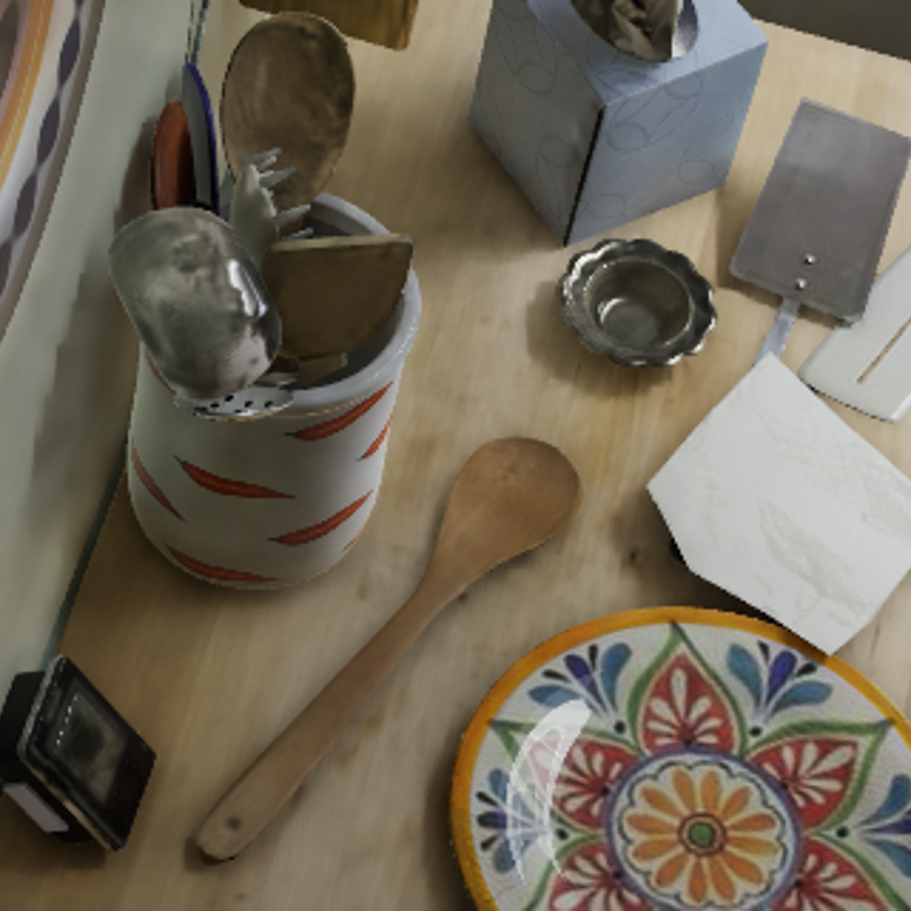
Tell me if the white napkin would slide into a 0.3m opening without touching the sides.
Yes.

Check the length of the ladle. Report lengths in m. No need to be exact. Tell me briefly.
About 0.1m.

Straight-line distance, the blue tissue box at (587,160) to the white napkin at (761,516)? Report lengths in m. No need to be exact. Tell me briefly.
0.2m or so.

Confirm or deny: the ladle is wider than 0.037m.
Yes.

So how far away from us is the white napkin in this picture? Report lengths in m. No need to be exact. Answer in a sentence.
It's roughly 2.0m from the lens.

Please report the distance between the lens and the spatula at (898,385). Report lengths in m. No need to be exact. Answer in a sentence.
It's roughly 2.1m from the lens.

